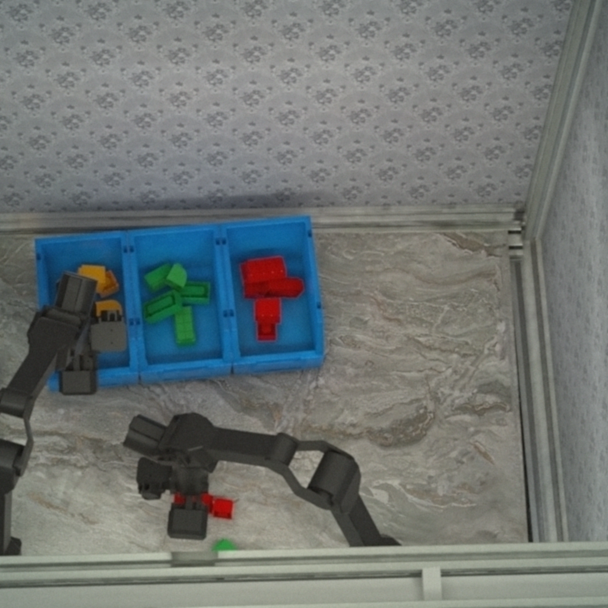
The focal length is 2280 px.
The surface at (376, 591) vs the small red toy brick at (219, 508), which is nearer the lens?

The surface at (376, 591) is nearer.

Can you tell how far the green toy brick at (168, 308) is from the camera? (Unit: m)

Approximately 3.77 meters.

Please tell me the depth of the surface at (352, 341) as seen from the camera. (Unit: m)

Around 3.81 meters.

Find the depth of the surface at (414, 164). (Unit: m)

Estimated at 3.81 meters.

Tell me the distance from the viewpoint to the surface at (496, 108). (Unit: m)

The camera is 3.66 meters from the surface at (496, 108).

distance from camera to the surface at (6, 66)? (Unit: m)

3.49 meters, roughly.

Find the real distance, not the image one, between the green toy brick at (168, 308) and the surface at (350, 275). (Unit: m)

I'd say 0.32 meters.

